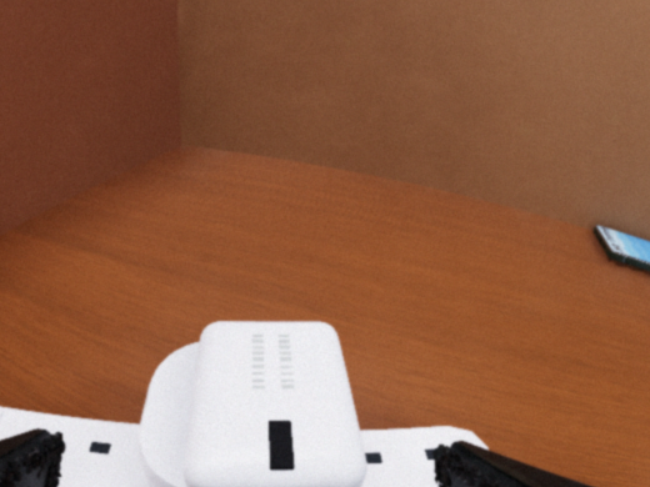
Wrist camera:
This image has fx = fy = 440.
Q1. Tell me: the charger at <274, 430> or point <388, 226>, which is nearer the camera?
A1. the charger at <274, 430>

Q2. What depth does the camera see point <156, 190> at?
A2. 38.1 cm

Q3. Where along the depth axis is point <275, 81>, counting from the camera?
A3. 45.1 cm

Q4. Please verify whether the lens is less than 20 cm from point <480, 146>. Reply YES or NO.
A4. NO

